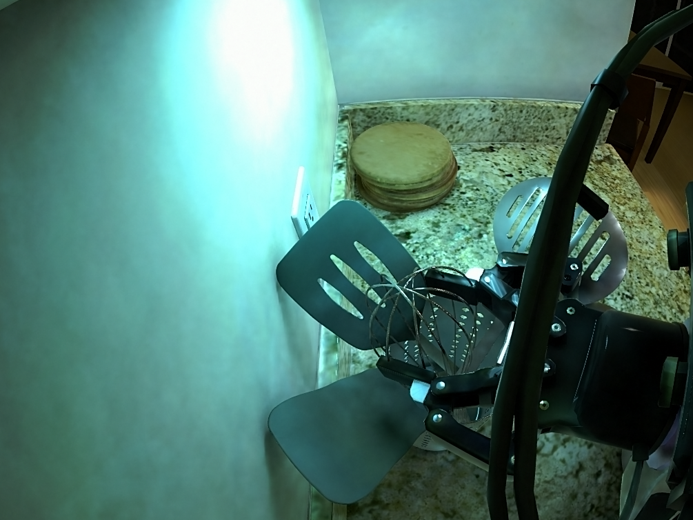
Work out how far the wire whisk at <414, 275> is from the camera's viewpoint. Reply in plain English.
Answer: The z-distance from the camera to the wire whisk at <414, 275> is 8.2 inches.
Which is further off, the spot at <334, 361> or the silver slotted spoon at <599, 286>? Reply in plain English.
Answer: Between the spot at <334, 361> and the silver slotted spoon at <599, 286>, the object deeper in the scene is the spot at <334, 361>.
Depth estimate for the round brown disc at <400, 204>, please. Reply in plain English.
Answer: The camera is separated from the round brown disc at <400, 204> by 24.0 inches.
Let me know the depth of the plain turner at <348, 454>. Reply in plain English.
Answer: The plain turner at <348, 454> sits 7.9 inches from the camera.
